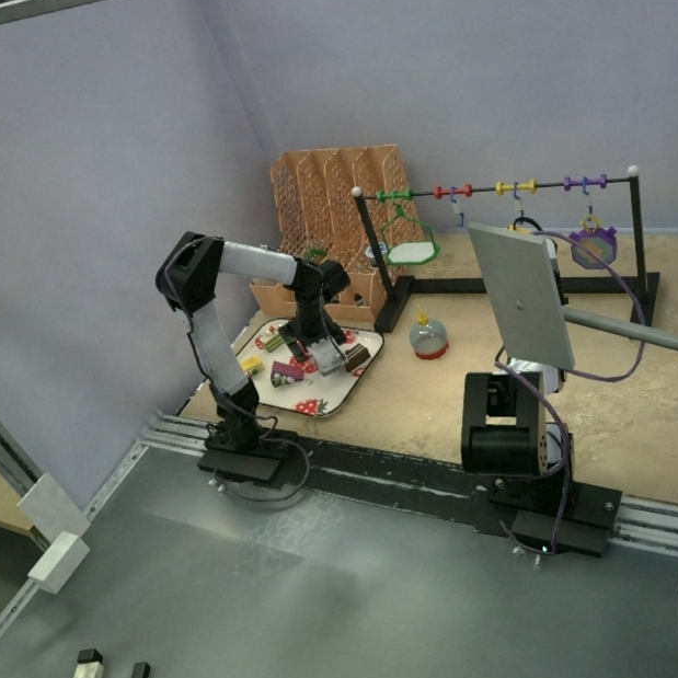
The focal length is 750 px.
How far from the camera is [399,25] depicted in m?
1.629

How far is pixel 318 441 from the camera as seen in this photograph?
58.39 inches

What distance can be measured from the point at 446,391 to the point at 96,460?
0.735m

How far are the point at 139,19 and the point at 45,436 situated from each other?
0.879 m

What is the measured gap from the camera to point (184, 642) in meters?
1.230

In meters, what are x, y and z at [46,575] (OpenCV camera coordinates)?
(-0.531, 0.429, 1.373)

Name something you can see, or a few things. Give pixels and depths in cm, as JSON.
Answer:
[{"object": "swing", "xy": [426, 252], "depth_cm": 158.6}, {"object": "clear globe ornament", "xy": [432, 337], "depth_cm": 153.8}, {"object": "hanging rack", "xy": [391, 314], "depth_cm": 168.7}]

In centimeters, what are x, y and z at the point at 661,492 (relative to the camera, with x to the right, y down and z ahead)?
(49.9, 23.8, 117.0)

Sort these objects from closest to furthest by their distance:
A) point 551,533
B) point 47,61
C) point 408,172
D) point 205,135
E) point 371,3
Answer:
point 551,533
point 47,61
point 371,3
point 205,135
point 408,172

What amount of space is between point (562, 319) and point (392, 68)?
128.2 cm

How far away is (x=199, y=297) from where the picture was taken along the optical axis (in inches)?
50.58

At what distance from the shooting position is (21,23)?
135.1cm

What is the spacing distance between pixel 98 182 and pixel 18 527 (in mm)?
734

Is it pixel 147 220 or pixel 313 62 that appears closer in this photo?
pixel 147 220

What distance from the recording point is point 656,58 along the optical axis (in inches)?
56.74

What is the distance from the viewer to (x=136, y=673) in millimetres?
1193

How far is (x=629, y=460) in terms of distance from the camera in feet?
4.043

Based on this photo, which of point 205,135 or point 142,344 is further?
point 205,135
